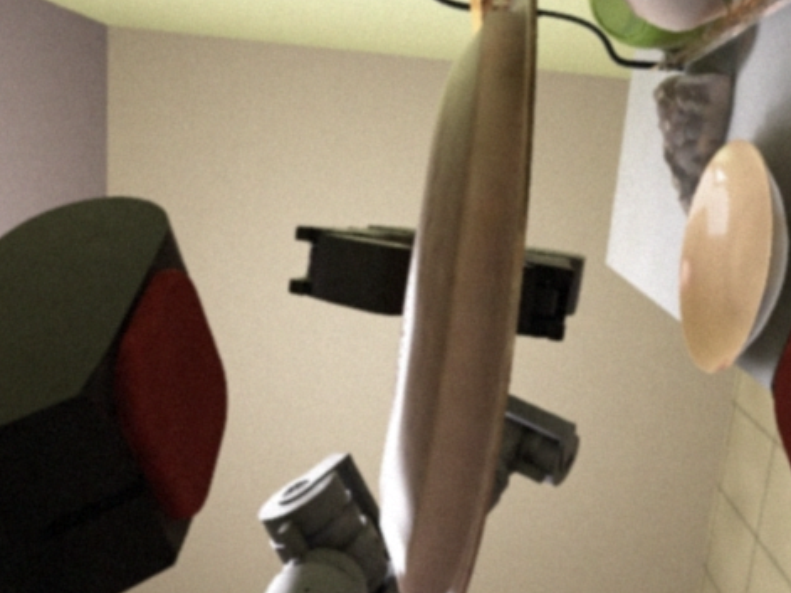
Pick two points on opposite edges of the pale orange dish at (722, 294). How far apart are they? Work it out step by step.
True span ≈ 23.2 cm
Edges: (717, 370), (750, 143)
Span in the image = √((750 - 717)² + (370 - 143)²) = 229 px
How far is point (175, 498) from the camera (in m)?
0.09
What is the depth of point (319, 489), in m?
0.63
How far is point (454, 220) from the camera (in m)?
0.17
